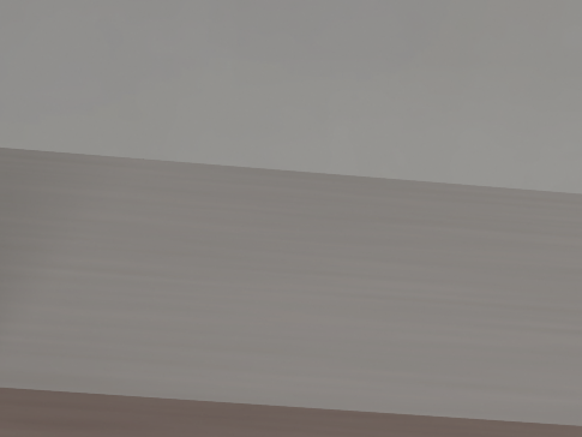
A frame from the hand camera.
Quick one: depth of the surface at x=323, y=293? Don't use digits.
nine hundred forty-four millimetres
does the surface at x=293, y=318 exceed 510 millimetres in distance from the camera
yes
Which sits in front relative to the camera, the surface at x=507, y=217 or the surface at x=402, y=393?
the surface at x=402, y=393
Give me the direct distance from the surface at x=111, y=345 to the surface at x=323, y=293. Don't use digits.
one hundred sixty-one millimetres
If you measured straight from the surface at x=119, y=191 to the surface at x=402, y=393 with a ruler, what would you get? Don't use digits.
three hundred ninety-one millimetres
